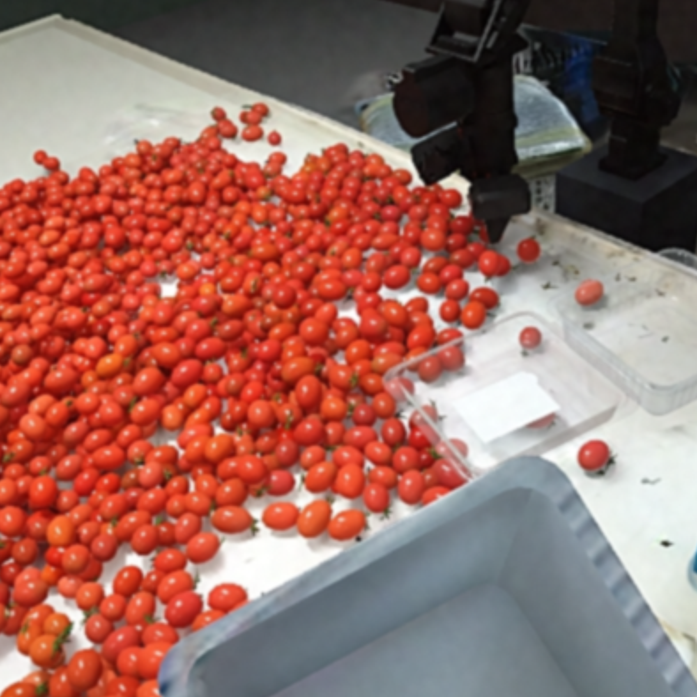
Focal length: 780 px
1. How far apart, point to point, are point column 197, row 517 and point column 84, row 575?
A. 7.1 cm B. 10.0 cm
B. 10.0 cm
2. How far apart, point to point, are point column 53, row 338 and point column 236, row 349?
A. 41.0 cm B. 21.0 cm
B. 21.0 cm
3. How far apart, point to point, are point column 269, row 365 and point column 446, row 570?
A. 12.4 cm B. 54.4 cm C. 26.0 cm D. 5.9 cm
B. 54.4 cm
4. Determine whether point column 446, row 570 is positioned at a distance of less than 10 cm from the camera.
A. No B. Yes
A. No
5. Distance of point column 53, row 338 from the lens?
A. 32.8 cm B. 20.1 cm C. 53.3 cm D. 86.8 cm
D. 86.8 cm
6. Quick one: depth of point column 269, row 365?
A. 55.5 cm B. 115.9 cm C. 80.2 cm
C. 80.2 cm
